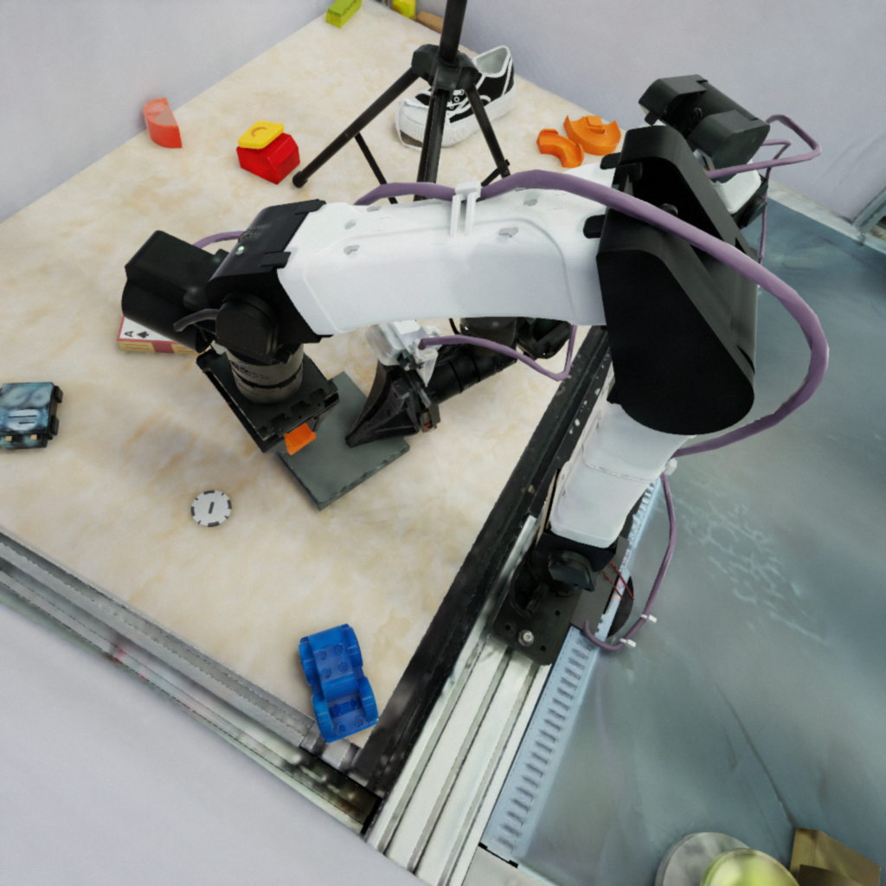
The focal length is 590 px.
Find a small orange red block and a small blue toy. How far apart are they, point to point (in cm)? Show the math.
Small orange red block: at (162, 122), depth ≈ 82.3 cm
Small blue toy: at (340, 674), depth ≈ 53.1 cm
Difference in the image plane ≈ 72.1 cm
Depth difference = 82.3 - 53.1 = 29.2 cm
Total distance = √(difference in the image plane² + depth difference²) = √(72.1² + 29.2²) = 77.8 cm
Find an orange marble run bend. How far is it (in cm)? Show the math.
Location: (571, 151)
Edge pixels: (538, 135), (582, 162)
Size in pixels = √((582 - 538)² + (162 - 135)²) = 52 px
Physical size ≈ 9.0 cm
Depth = focal length × physical size / size in pixels = 590 × 9.0 / 52 = 102.1 cm
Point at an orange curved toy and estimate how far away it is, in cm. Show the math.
Location: (590, 136)
Edge pixels: (566, 135), (621, 135)
Size in pixels = 621 - 566 = 55 px
Physical size ≈ 9.9 cm
Depth = focal length × physical size / size in pixels = 590 × 9.9 / 55 = 106.2 cm
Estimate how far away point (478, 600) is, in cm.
63.9
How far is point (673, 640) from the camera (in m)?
0.642
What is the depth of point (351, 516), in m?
0.642
